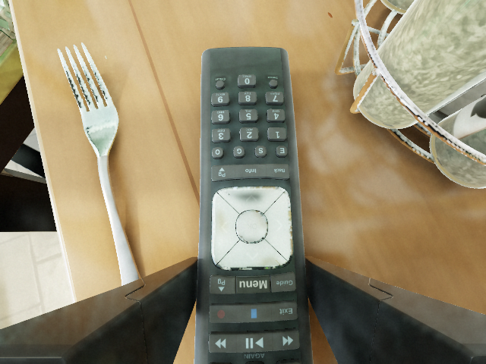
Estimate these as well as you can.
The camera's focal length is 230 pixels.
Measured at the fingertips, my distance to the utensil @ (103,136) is 120 millimeters.
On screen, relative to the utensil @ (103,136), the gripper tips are lower.
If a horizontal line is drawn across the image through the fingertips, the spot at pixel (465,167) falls above it.
